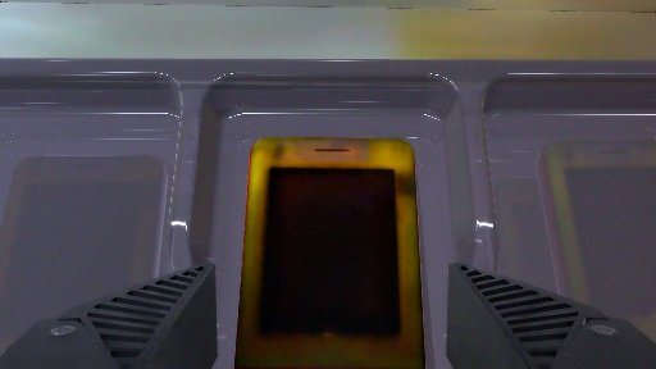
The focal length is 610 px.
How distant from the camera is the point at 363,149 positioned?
0.664 ft

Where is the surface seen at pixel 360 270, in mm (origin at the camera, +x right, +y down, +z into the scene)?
(10, 26, 185)

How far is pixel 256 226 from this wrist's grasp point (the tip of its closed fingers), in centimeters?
3.5

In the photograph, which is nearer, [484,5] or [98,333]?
[98,333]

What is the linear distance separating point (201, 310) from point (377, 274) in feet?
0.19

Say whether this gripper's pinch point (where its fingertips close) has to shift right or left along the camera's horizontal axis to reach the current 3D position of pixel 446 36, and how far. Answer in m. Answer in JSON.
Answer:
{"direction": "right", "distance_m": 0.060}

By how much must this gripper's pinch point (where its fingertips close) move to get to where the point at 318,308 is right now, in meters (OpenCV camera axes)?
(-0.004, 0.002, 0.003)

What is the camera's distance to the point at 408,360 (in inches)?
6.85

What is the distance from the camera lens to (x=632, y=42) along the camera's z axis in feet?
1.03

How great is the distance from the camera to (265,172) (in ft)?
0.65

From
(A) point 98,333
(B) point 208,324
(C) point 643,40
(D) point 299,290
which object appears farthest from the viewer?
(C) point 643,40

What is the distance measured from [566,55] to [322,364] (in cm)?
21.8

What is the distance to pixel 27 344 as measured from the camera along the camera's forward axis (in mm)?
116

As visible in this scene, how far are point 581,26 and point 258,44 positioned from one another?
0.17m

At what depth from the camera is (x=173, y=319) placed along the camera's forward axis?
0.13 m

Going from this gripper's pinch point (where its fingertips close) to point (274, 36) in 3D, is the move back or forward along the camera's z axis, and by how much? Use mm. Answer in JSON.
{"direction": "forward", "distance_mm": 137}

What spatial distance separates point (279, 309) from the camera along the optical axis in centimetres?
18.0

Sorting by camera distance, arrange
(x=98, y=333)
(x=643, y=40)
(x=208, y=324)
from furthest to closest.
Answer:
(x=643, y=40) → (x=208, y=324) → (x=98, y=333)

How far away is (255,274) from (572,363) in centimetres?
10.1

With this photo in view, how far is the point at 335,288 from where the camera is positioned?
0.18 meters

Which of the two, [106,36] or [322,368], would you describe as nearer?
[322,368]

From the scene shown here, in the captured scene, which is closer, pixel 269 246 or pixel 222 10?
pixel 269 246

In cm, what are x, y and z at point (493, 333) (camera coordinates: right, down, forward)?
(3.4, 3.1, 12.5)

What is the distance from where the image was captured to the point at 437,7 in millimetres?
322

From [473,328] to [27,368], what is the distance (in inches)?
3.70

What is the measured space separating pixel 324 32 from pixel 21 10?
0.16 meters

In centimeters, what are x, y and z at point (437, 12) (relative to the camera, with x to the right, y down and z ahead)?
(5.8, -9.1, 32.1)
